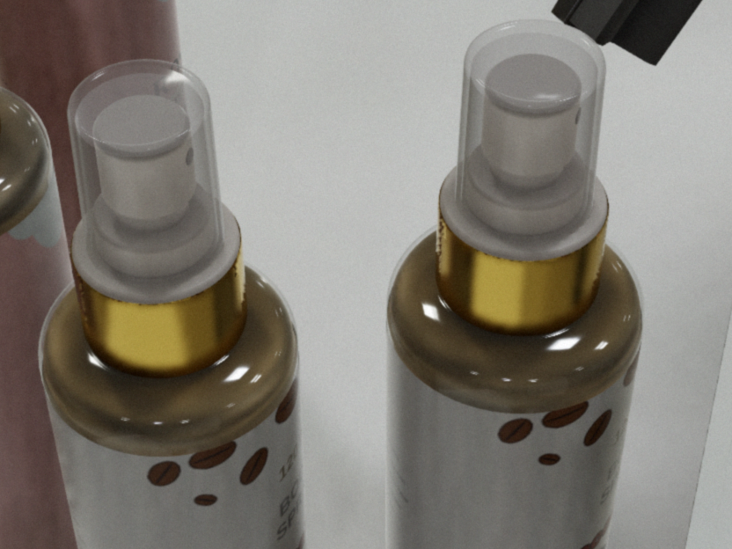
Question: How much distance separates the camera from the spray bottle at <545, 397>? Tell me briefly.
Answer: Seen from the camera, the spray bottle at <545, 397> lies at a depth of 273 millimetres.

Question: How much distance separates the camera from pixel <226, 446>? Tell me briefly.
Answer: Seen from the camera, pixel <226, 446> lies at a depth of 272 millimetres.

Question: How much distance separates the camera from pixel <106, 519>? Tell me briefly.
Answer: Seen from the camera, pixel <106, 519> lies at a depth of 286 millimetres.

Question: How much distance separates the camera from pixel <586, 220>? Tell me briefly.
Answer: Seen from the camera, pixel <586, 220> lies at a depth of 267 millimetres.

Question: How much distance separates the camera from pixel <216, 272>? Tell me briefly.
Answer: Seen from the camera, pixel <216, 272> lies at a depth of 260 millimetres.

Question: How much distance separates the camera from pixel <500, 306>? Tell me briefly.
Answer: Seen from the camera, pixel <500, 306> lies at a depth of 270 millimetres.

